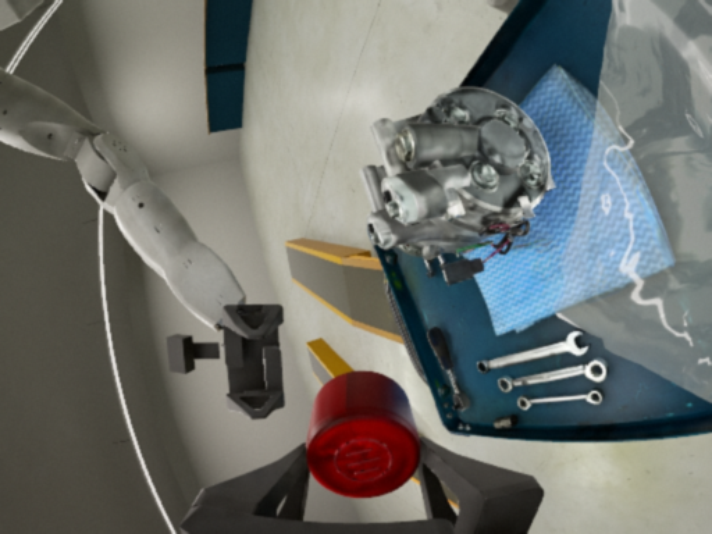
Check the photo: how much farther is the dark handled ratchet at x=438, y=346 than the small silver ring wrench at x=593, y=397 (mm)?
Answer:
about 218 millimetres
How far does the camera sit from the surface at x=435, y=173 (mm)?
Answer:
about 181 millimetres
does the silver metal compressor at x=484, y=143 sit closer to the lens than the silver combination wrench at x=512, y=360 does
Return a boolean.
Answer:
true
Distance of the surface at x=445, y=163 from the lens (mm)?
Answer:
about 187 millimetres
